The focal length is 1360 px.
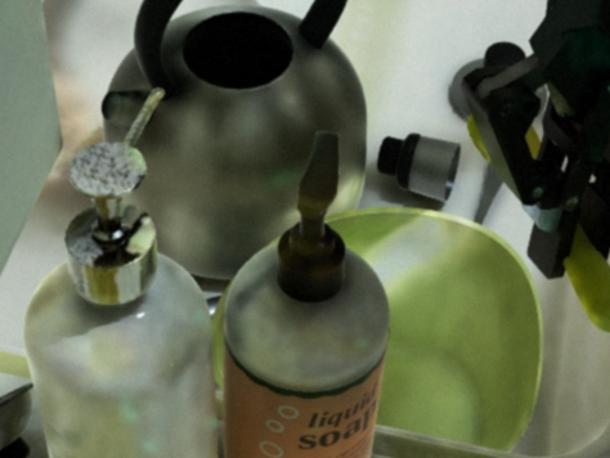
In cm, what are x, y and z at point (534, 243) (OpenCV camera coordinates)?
(10.5, 0.7, 62.4)

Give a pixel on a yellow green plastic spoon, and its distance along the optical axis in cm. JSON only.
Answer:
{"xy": [586, 266], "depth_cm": 60.6}

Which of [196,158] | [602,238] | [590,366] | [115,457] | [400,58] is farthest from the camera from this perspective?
[400,58]

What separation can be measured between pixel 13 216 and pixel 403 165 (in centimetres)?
70.7

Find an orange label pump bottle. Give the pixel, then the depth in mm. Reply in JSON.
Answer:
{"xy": [335, 360], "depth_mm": 520}

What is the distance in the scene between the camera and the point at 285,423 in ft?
1.79

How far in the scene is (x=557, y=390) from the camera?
0.84 m

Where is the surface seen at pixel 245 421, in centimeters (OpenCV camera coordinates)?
(-2.5, 7.9, 56.1)

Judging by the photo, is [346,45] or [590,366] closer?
[590,366]

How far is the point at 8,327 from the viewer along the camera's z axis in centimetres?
89.0

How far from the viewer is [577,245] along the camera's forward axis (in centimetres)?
61.5

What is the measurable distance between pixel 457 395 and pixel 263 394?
1.143 ft

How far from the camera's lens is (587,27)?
0.54 metres

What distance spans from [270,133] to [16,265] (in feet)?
0.68

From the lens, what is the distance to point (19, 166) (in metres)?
0.25

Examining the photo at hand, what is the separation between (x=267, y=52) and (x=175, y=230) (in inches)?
5.64

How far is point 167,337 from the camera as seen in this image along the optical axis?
506mm

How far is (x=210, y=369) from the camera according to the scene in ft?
1.77
